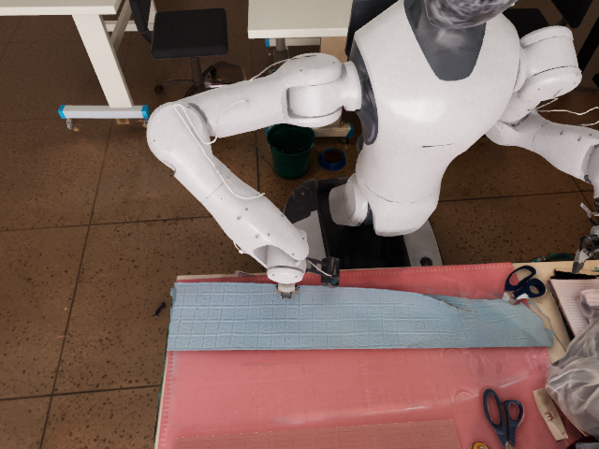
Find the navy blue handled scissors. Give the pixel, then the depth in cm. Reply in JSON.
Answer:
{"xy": [506, 425], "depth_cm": 96.3}

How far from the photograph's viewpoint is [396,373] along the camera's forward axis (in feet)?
3.412

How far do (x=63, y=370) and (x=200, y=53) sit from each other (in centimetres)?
161.6

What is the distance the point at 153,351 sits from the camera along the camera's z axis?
185.4 cm

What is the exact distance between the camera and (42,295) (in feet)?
6.564

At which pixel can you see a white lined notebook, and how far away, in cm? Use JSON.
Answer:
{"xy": [573, 314], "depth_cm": 109.8}

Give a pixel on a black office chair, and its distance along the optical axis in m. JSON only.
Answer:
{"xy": [174, 36], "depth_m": 2.376}

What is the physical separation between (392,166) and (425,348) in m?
0.437

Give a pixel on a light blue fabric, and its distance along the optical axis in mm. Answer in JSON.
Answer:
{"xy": [211, 311], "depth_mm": 1116}

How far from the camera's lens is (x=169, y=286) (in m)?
2.033

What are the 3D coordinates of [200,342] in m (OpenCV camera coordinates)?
(-0.234, 0.281, 1.075)

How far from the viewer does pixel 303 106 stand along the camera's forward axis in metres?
0.879

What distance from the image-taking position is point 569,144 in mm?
1030

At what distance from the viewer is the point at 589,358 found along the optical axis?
95.0cm

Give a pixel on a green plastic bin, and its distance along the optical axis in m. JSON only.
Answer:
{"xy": [285, 152], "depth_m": 2.248}

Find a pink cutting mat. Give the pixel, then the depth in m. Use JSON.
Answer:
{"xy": [435, 384], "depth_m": 1.025}

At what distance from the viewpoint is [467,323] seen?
3.631 ft

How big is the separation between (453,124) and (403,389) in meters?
0.586

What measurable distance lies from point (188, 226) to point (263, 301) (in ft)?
3.964

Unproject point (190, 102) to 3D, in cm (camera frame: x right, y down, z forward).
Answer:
(-19.4, -21.8, 80.6)

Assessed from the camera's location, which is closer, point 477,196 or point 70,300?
point 70,300

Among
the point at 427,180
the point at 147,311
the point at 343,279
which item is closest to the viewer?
the point at 427,180
